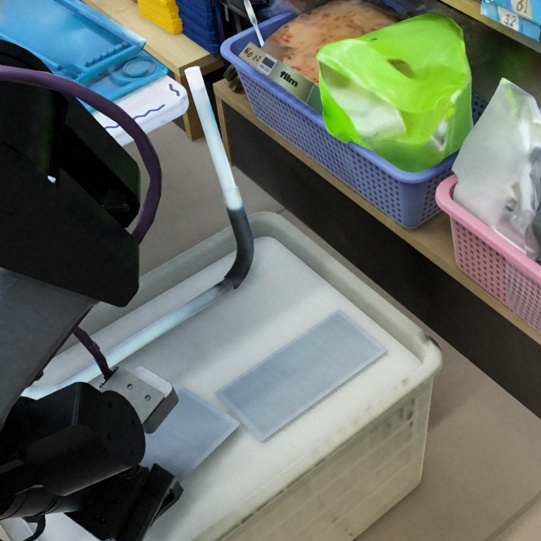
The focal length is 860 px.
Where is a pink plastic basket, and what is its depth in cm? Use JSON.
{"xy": [538, 291], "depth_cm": 93.4}
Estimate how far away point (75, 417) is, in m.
0.566
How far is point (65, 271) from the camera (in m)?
0.426
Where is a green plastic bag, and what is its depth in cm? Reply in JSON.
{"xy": [393, 92], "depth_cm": 97.6}
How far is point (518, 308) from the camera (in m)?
0.994
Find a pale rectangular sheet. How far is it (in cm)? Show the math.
Pixel: (294, 384)
Endpoints: (237, 417), (362, 327)
Size in the image = sqrt((362 - 237)^2 + (417 - 327)^2) = 154 px
True size: about 16.5 cm
Distance from the camera = focal length * true size / size in the image = 860 * 16.5 / 154 = 92.1 cm
